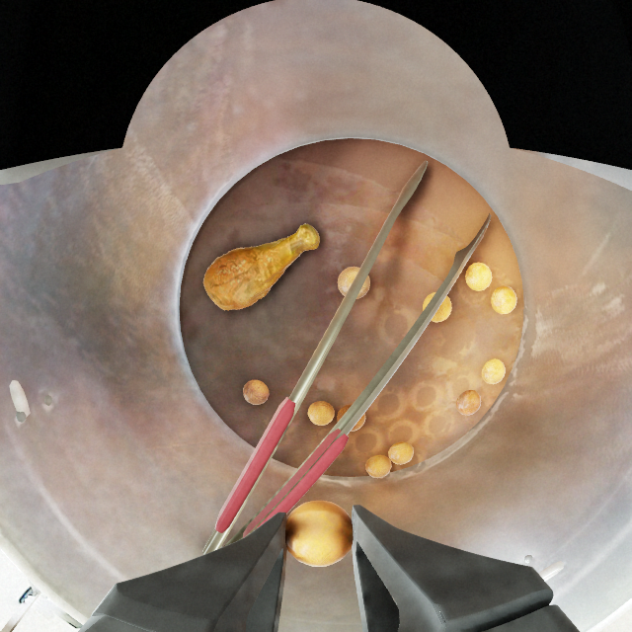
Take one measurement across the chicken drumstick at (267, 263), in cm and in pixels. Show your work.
Physical span ≈ 10.3 cm
Endpoints: (208, 295), (318, 236)
Span in the image = sqrt((318 - 208)^2 + (295 - 236)^2) = 125 px
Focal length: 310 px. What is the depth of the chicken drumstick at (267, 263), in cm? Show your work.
Distance from the camera = focal length * physical span / span in the image = 310 * 10.3 / 125 = 25.5 cm
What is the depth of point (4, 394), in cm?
9.6
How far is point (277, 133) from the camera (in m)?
0.207
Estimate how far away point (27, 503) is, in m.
0.091
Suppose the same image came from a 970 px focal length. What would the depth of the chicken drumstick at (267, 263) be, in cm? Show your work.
Distance from the camera = focal length * physical span / span in the image = 970 * 10.3 / 125 = 79.9 cm
